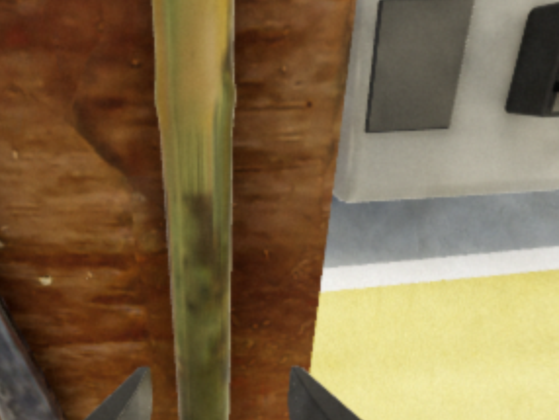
(1) Estimate how far from the lens the surface at column 24, row 188 is. Round it.
Solution: Approx. 6 in.
(2) Which of the surface at column 178, row 211 or the surface at column 253, row 348 is the shorter distance from the camera?
Solution: The surface at column 178, row 211.
(3) The surface at column 243, row 233 — depth? Round it.
Solution: Approx. 7 in.
(4) What's the z-distance of the surface at column 454, row 288 from the camera? Round it.
Solution: Approx. 43 in.
(5) Quick sanity check: the surface at column 421, row 0 more than 20 in out from the camera?
Solution: Yes.
(6) Give me the range from the camera to the surface at column 339, row 24. Round it.
Solution: Approx. 6 in.
(7) how far is the surface at column 454, row 288 from the surface at column 24, row 188 in real life
Round it.
Solution: Approx. 45 in.
